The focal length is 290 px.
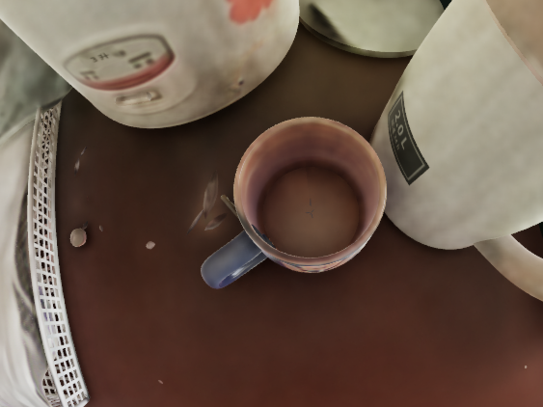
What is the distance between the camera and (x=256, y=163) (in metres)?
0.187

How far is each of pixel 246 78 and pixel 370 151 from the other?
13.0 centimetres

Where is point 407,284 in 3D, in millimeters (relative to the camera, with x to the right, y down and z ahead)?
(111, 69, 217)

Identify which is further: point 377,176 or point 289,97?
point 289,97

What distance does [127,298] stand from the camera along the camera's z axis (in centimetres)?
24.6

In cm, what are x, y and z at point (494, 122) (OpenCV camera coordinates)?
(8.4, -3.0, 8.5)

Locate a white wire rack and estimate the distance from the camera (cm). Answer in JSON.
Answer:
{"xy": [80, 389], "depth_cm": 21.8}

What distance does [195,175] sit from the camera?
263mm

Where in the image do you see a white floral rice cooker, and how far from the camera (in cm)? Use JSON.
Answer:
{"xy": [141, 35], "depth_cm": 14.3}

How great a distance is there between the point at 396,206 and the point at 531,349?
21.8 centimetres

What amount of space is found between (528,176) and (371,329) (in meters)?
0.172

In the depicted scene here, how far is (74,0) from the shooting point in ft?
0.336

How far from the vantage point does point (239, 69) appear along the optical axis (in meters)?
0.215

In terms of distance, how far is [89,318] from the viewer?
0.246 meters

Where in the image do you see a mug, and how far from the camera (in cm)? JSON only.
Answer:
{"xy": [299, 177], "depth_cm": 24.3}

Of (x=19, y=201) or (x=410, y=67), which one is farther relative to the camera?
(x=19, y=201)

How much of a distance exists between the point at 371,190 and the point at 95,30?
201 mm

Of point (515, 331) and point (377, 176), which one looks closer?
point (377, 176)

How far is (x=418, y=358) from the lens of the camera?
0.201m

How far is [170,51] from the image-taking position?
0.164m
